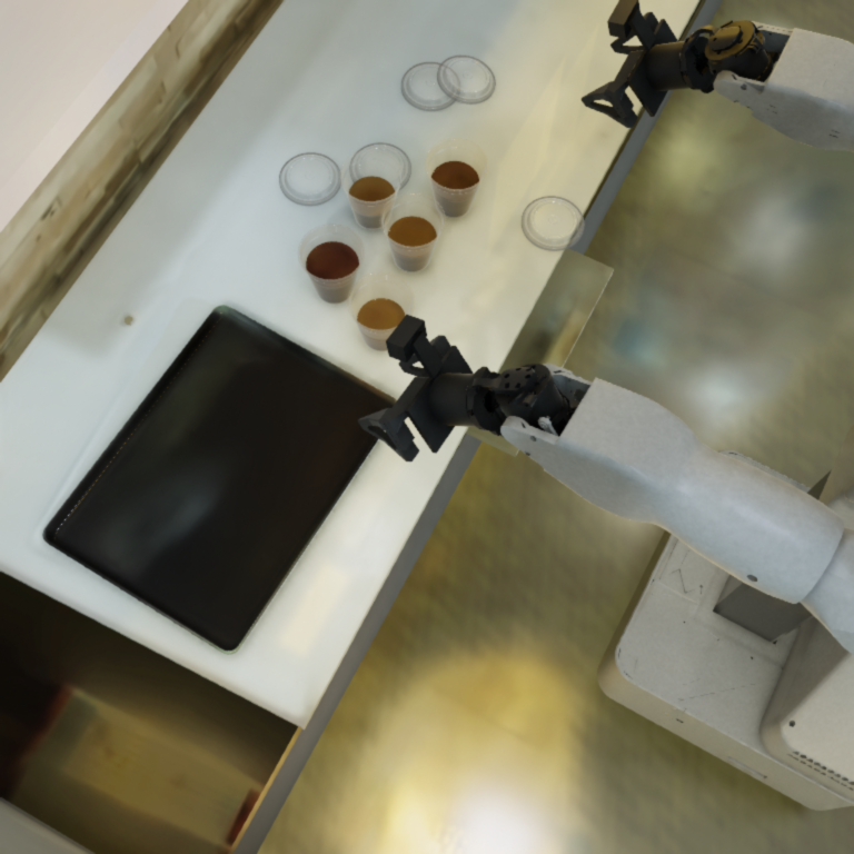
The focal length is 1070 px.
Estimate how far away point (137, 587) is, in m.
1.369
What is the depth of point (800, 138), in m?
1.286
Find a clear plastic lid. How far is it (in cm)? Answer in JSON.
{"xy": [543, 227], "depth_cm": 158.6}
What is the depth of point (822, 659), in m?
1.758
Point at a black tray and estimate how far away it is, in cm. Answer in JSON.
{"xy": [238, 418], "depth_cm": 146.4}
